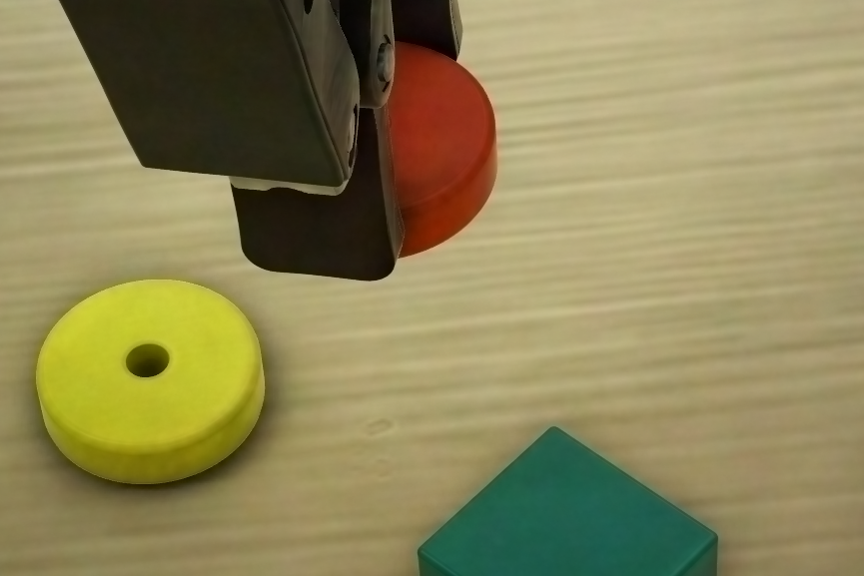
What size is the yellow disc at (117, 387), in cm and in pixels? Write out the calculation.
Real span ≈ 3.7 cm
Edge pixels: (40, 403), (261, 359)
Apparent span = √((261 − 40)² + (403 − 359)²) = 225 px
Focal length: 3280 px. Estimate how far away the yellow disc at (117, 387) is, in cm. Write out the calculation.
Depth = focal length × real span ÷ apparent span = 3280 × 3.7 ÷ 225 = 53.9 cm
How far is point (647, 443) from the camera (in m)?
0.535
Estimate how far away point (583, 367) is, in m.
0.547
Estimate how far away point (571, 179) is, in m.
0.576
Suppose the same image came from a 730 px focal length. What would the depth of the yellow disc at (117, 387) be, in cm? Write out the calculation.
Depth = focal length × real span ÷ apparent span = 730 × 3.7 ÷ 225 = 12.0 cm
